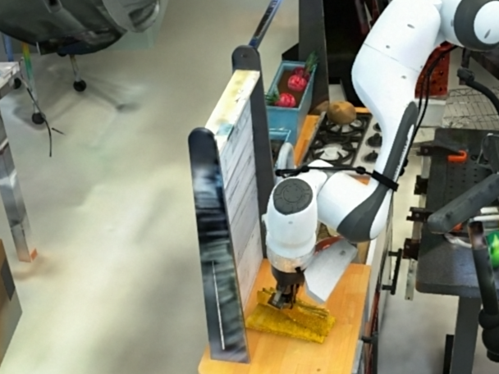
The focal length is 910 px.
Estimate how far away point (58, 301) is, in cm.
289.9
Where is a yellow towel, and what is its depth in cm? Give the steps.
Pixel: (317, 330)
Opposite edges: (256, 306), (328, 334)
Apparent size = sqrt((328 - 256)^2 + (334 - 306)^2) = 77 px
Physical size: about 16.7 cm
Depth = focal length * physical size / apparent size = 910 * 16.7 / 77 = 197.4 cm
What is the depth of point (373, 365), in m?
2.122
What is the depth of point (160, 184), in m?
3.412
